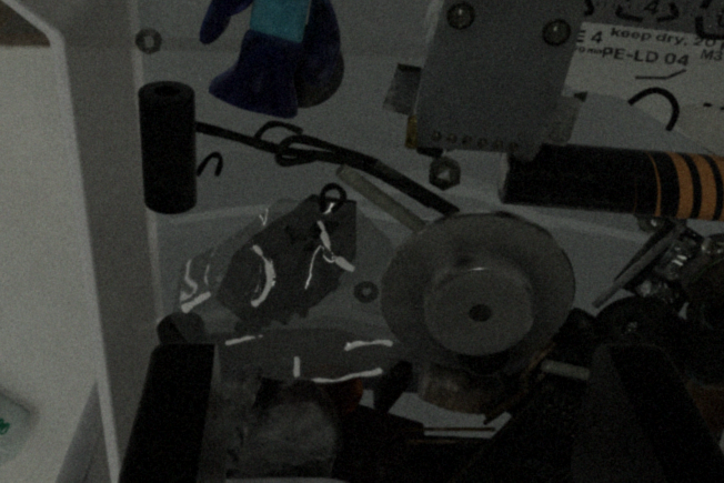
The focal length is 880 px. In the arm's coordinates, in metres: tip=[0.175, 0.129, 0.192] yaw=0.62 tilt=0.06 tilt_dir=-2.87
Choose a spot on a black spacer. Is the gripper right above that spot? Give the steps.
Black spacer: at (177, 121)
Spot straight below the gripper: (382, 74)
Offset right in the image ≈ -0.042 m
Offset up in the image ≈ -0.008 m
Image right, in the arm's axes = (cos(yaw), sin(yaw)) = (cos(0.62), sin(0.62)) = (0.814, 0.581)
Image up, in the arm's axes = (-sin(yaw), cos(yaw)) = (-0.581, 0.814)
Move = offset right × image right + offset up × image up = -0.042 × (0.814, 0.581) + (-0.008) × (-0.581, 0.814) = (-0.030, -0.031) m
Goal = tip + move = (0.175, 0.129) + (-0.030, -0.031) = (0.145, 0.098) m
Distance to move = √((-0.030)² + (-0.031)²) = 0.043 m
Lined up (within 0.02 m)? 0.043 ≥ 0.02, so no
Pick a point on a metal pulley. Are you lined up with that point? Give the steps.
Metal pulley: at (430, 295)
Spot straight below the gripper: (382, 74)
Offset right in the image ≈ 0.012 m
Offset up in the image ≈ -0.045 m
Image right, in the arm's axes = (cos(yaw), sin(yaw)) = (cos(0.62), sin(0.62)) = (0.814, 0.581)
Image up, in the arm's axes = (-sin(yaw), cos(yaw)) = (-0.581, 0.814)
Move = offset right × image right + offset up × image up = 0.012 × (0.814, 0.581) + (-0.045) × (-0.581, 0.814) = (0.036, -0.030) m
Goal = tip + move = (0.175, 0.129) + (0.036, -0.030) = (0.211, 0.099) m
Distance to move = √(0.036² + (-0.030)²) = 0.047 m
Lined up (within 0.02 m)? 0.047 ≥ 0.02, so no
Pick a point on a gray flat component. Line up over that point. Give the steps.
Gray flat component: at (505, 96)
Spot straight below the gripper: (382, 74)
Offset right in the image ≈ 0.024 m
Offset up in the image ≈ 0.003 m
Image right, in the arm's axes = (cos(yaw), sin(yaw)) = (cos(0.62), sin(0.62)) = (0.814, 0.581)
Image up, in the arm's axes = (-sin(yaw), cos(yaw)) = (-0.581, 0.814)
Move = offset right × image right + offset up × image up = 0.024 × (0.814, 0.581) + 0.003 × (-0.581, 0.814) = (0.018, 0.016) m
Goal = tip + move = (0.175, 0.129) + (0.018, 0.016) = (0.193, 0.145) m
Distance to move = √(0.018² + 0.016²) = 0.024 m
Lined up before moving (within 0.02 m)? 0.024 ≥ 0.02, so no
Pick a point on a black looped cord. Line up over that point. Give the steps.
Black looped cord: at (342, 158)
Spot straight below the gripper: (382, 74)
Offset right in the image ≈ -0.008 m
Offset up in the image ≈ -0.018 m
Image right, in the arm's axes = (cos(yaw), sin(yaw)) = (cos(0.62), sin(0.62)) = (0.814, 0.581)
Image up, in the arm's axes = (-sin(yaw), cos(yaw)) = (-0.581, 0.814)
Move = offset right × image right + offset up × image up = -0.008 × (0.814, 0.581) + (-0.018) × (-0.581, 0.814) = (0.004, -0.019) m
Goal = tip + move = (0.175, 0.129) + (0.004, -0.019) = (0.179, 0.110) m
Distance to move = √(0.004² + (-0.019)²) = 0.019 m
Lined up before moving (within 0.02 m)? 0.019 < 0.02, so yes
